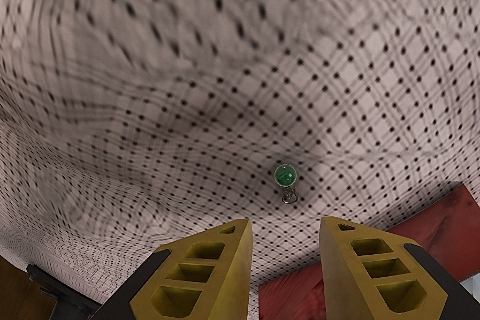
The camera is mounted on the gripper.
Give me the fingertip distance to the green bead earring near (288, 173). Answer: 2.4cm from the fingertips.
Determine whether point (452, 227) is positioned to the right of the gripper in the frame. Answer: yes
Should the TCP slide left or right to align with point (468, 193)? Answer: Confirmed: right.
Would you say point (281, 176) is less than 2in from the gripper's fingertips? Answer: yes
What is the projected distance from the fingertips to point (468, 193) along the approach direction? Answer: 1.9cm.
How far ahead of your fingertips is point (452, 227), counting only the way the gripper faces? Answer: About 0.7cm.
